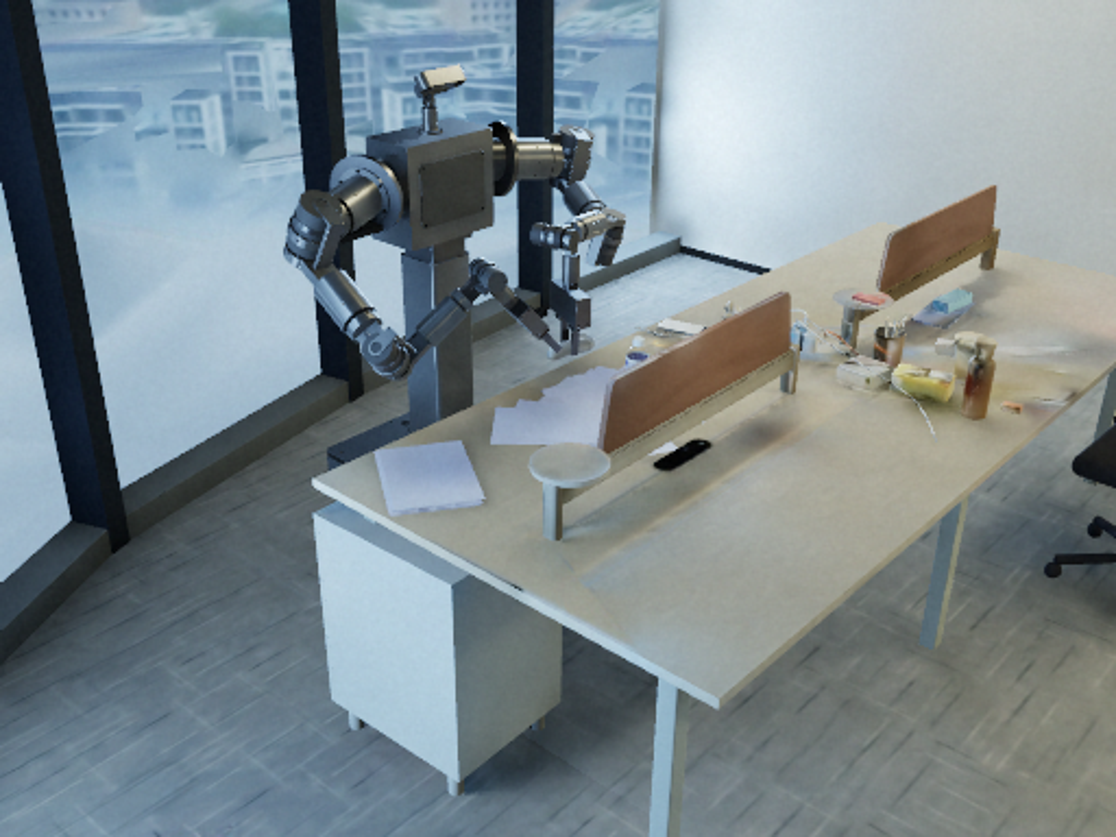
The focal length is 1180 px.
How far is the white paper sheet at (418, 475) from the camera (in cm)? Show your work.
Physical size ≈ 20.9 cm
Edge pixels: (386, 480), (472, 469)
Size in the image = sqrt((472 - 386)^2 + (480 - 469)^2) = 87 px
Distance = focal length * physical size / size in the image = 1180 * 20.9 / 87 = 283.5 cm
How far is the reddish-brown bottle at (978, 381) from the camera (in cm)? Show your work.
Physical size ≈ 22.7 cm
Edge pixels: (972, 419), (987, 337)
Size in the image = sqrt((987 - 972)^2 + (419 - 337)^2) = 83 px
Distance = focal length * physical size / size in the image = 1180 * 22.7 / 83 = 322.7 cm
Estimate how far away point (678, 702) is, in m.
2.321
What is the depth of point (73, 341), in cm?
355.8
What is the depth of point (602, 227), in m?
3.204
